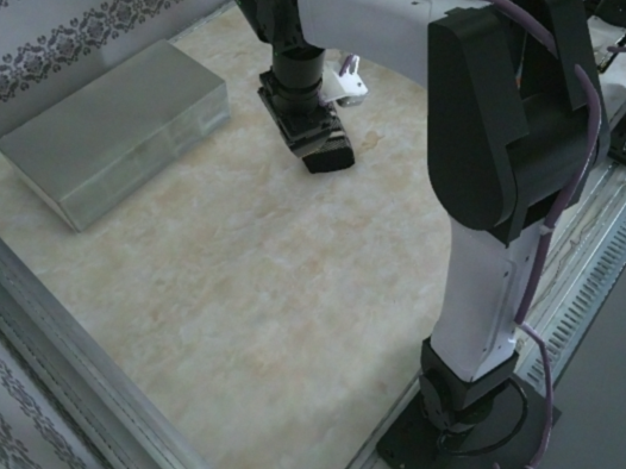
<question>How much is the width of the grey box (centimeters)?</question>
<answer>Approx. 17.1 cm</answer>
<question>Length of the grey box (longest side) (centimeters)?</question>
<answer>Approx. 31.1 cm</answer>
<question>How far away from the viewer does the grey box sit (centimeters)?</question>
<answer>Approx. 72.0 cm</answer>
